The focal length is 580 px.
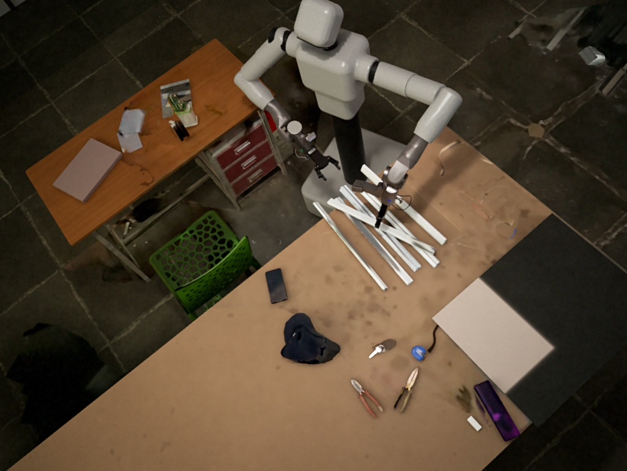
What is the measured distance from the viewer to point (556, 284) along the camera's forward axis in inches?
85.69

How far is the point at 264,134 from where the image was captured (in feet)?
10.113

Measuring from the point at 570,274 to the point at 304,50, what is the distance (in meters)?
1.324

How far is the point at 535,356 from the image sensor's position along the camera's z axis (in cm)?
207.7

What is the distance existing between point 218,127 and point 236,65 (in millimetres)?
390

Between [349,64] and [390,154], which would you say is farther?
[390,154]

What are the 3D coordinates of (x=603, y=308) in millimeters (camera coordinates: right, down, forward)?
(1055, 264, 2111)

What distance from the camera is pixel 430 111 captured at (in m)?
2.029

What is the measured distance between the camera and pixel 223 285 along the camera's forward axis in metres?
2.699

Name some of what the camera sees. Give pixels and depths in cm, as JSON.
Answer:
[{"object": "dark blue cap", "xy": [322, 351], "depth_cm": 216.5}, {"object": "green plastic chair", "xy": [207, 289], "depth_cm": 257.8}, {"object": "flat rectangular block", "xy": [85, 181], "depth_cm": 278.3}, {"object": "drawer", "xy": [221, 159], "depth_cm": 299.7}, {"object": "white profile", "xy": [395, 233], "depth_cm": 234.4}]

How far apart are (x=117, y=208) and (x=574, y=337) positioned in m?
2.016

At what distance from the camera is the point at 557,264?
7.253 ft

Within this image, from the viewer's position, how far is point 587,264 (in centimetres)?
219.0

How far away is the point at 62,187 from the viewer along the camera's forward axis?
9.158ft

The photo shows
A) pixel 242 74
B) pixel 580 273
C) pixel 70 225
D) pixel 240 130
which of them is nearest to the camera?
pixel 580 273

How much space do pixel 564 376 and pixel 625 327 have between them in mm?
288

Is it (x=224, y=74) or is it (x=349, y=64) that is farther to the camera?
(x=224, y=74)

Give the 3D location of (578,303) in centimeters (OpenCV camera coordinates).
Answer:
(97.4, 24.9, 213.4)
